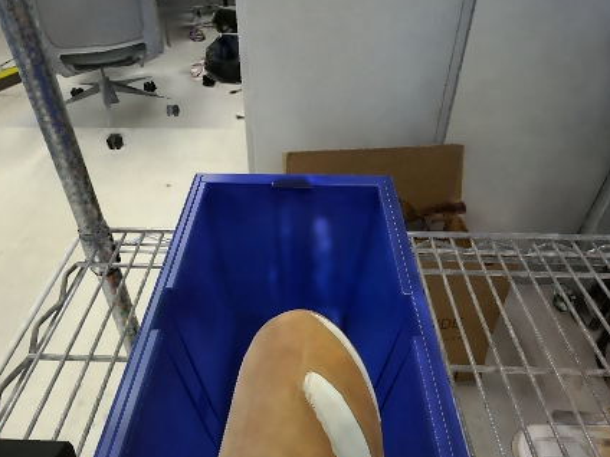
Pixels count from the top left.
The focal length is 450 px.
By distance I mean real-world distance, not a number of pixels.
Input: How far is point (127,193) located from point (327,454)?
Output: roughly 70.1in
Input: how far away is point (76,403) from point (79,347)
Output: roughly 6.7in
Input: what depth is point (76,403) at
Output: roughly 42.5in
